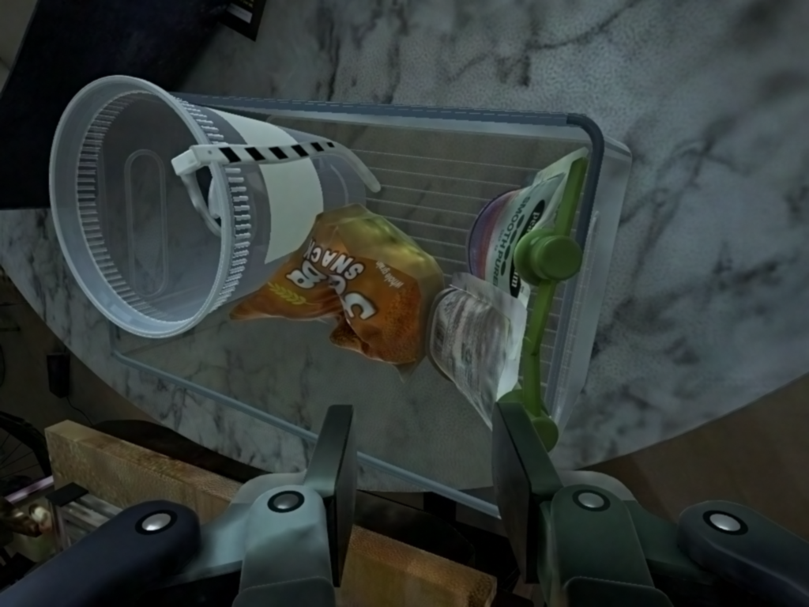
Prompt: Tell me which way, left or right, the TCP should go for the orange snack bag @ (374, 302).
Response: left

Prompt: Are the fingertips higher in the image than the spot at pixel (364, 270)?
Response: no

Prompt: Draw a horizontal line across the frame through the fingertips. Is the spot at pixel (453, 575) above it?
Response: no

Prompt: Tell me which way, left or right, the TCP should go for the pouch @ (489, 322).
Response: right

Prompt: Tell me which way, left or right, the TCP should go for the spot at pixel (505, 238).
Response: right

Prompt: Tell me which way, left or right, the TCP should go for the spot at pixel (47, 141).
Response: left

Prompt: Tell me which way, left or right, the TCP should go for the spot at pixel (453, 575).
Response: right

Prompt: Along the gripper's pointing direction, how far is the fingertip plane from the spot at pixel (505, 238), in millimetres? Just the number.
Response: 105

